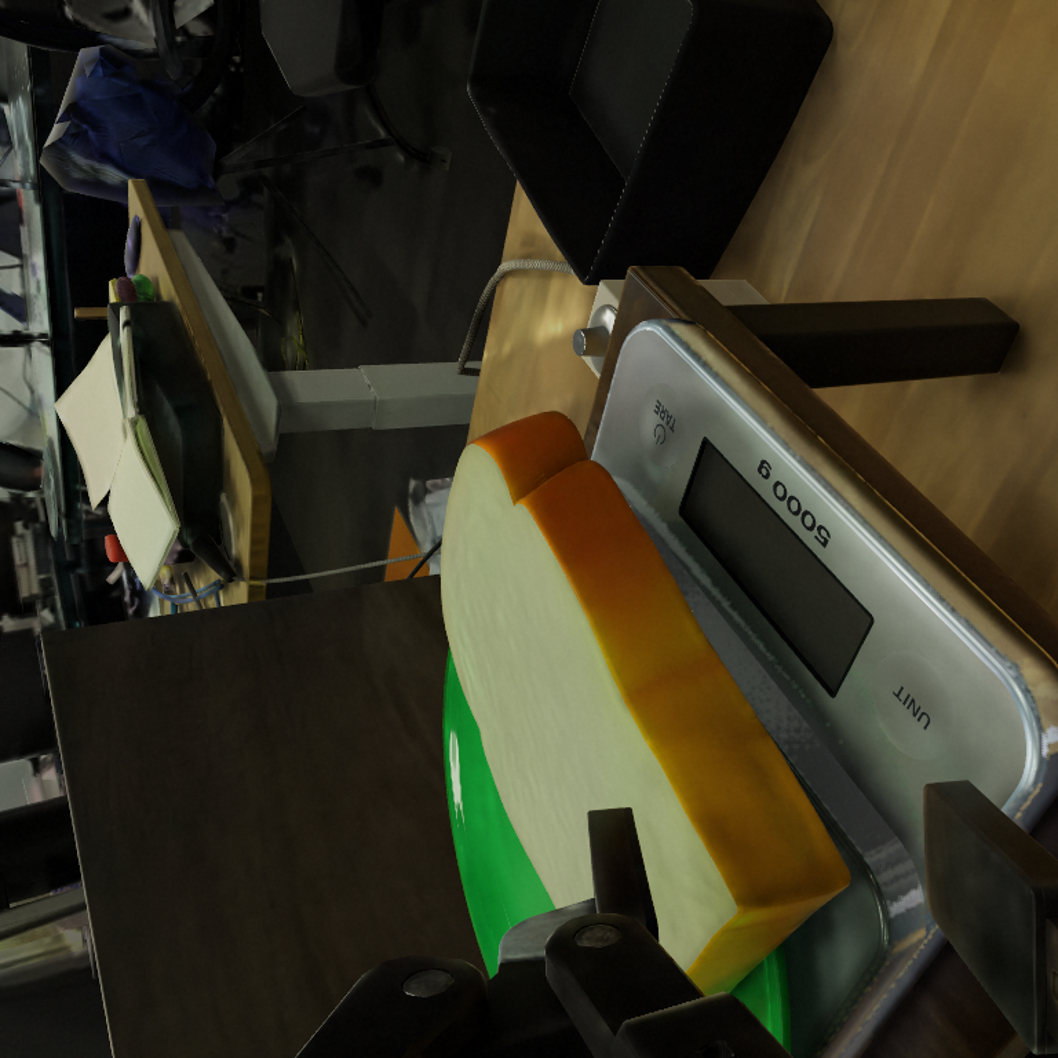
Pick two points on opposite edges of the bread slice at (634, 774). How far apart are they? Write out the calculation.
Physical size ≈ 13.0 cm
Endpoints: (453, 476), (753, 969)
Size in the image = sqrt((753 - 453)^2 + (969 - 476)^2) = 577 px
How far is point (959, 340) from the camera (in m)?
0.344
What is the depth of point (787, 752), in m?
0.222
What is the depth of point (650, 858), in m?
0.200
